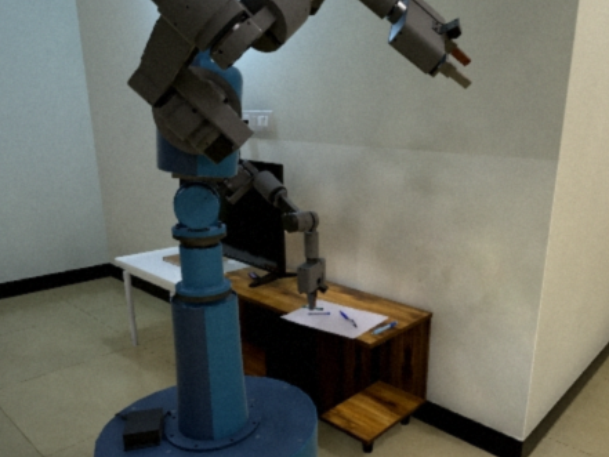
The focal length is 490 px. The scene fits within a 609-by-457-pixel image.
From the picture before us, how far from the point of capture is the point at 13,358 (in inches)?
95.94

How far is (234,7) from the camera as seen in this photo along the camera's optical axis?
58.6cm

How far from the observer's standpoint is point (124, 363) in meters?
2.334

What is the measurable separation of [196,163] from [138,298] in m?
2.285

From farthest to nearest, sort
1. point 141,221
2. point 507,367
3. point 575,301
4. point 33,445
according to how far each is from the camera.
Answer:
point 141,221 > point 33,445 > point 575,301 > point 507,367

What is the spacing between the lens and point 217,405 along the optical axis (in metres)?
1.280

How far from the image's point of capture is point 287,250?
2.203m

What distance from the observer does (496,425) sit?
4.999 ft

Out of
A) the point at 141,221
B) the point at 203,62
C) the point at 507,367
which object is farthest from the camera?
the point at 141,221

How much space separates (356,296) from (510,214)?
67.6cm

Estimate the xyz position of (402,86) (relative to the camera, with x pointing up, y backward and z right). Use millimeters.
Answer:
(467, -1629, 330)

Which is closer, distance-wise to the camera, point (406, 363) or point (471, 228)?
point (471, 228)

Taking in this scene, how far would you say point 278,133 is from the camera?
213.2 cm

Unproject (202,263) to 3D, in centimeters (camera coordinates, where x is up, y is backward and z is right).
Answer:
(-8.7, -123.5, -23.8)

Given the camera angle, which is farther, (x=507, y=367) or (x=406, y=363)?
(x=406, y=363)

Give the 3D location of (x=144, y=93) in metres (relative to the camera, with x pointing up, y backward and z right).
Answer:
(0.199, -0.800, -0.231)

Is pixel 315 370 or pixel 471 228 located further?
pixel 315 370

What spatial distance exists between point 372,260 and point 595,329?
1.031 meters

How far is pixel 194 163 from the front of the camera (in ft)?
3.615

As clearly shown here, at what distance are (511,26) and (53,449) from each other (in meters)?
1.955

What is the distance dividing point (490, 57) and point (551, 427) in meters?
1.324

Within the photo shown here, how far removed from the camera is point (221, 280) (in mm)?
1278

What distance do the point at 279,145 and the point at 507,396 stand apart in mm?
1338
